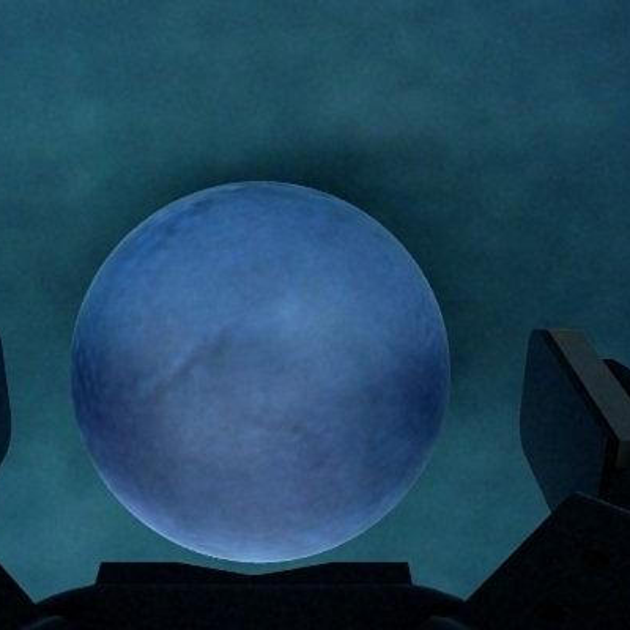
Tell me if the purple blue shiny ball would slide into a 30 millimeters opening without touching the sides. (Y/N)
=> N
